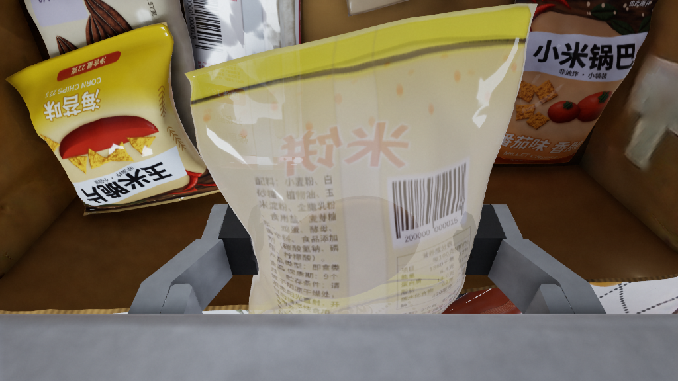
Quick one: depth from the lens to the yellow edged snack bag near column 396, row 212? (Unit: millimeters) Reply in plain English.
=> The range from the camera to the yellow edged snack bag near column 396, row 212 is 106 millimeters.
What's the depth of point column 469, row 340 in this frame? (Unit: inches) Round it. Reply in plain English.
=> Seen from the camera, point column 469, row 340 lies at a depth of 3 inches.
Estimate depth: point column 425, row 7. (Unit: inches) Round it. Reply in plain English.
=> The depth of point column 425, row 7 is 9 inches.
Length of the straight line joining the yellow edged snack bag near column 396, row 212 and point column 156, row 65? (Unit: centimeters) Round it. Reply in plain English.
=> The yellow edged snack bag near column 396, row 212 and point column 156, row 65 sit about 14 centimeters from each other.
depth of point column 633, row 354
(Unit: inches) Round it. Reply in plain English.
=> In camera coordinates, point column 633, row 354 has a depth of 3 inches.
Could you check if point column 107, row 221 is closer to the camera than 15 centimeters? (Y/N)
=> N
